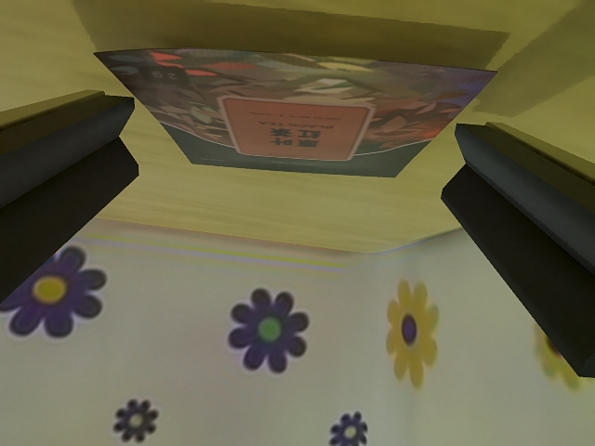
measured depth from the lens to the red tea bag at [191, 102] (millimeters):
113
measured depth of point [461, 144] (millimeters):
112
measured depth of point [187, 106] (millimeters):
116
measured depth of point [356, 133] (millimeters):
125
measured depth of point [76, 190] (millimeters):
91
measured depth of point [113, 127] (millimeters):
106
